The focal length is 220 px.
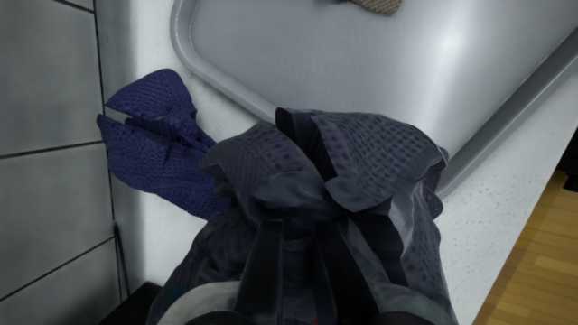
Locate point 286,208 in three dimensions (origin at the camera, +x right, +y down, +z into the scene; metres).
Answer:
(-0.001, 0.015, 0.074)

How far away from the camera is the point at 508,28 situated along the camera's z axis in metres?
0.220

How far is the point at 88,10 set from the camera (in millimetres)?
336

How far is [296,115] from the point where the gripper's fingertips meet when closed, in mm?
64

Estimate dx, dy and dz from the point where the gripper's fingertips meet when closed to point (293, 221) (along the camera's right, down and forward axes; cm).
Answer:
(-0.1, -0.6, 1.4)

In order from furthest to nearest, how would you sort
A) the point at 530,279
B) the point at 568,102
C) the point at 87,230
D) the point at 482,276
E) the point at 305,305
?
1. the point at 530,279
2. the point at 87,230
3. the point at 482,276
4. the point at 568,102
5. the point at 305,305

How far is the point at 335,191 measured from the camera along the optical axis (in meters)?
0.082

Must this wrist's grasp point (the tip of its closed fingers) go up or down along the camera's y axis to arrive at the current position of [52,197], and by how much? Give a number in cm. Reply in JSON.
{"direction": "down", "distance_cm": 2.5}

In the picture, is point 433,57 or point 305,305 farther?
point 433,57

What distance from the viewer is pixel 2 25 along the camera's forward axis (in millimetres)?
260

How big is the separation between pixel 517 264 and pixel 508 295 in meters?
0.176

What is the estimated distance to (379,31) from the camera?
0.250 meters

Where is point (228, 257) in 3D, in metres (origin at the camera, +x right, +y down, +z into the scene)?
(-0.025, 0.039, 0.093)

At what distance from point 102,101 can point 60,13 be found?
12.6cm

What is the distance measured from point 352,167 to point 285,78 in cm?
22.6

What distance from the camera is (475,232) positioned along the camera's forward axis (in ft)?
0.909

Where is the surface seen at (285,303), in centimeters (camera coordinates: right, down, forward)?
(-0.1, 4.2, 6.6)

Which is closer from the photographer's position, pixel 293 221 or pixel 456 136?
pixel 293 221

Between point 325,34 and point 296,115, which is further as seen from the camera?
point 325,34

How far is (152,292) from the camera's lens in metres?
0.446

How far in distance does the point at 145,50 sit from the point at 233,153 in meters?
0.341

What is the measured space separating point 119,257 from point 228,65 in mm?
470

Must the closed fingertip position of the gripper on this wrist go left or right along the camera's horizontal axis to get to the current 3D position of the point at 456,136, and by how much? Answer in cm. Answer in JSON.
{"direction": "right", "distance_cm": 18.7}

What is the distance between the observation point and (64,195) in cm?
35.9

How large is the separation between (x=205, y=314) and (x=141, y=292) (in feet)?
1.805

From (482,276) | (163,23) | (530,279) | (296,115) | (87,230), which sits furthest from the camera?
(530,279)

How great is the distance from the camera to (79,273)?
410 mm
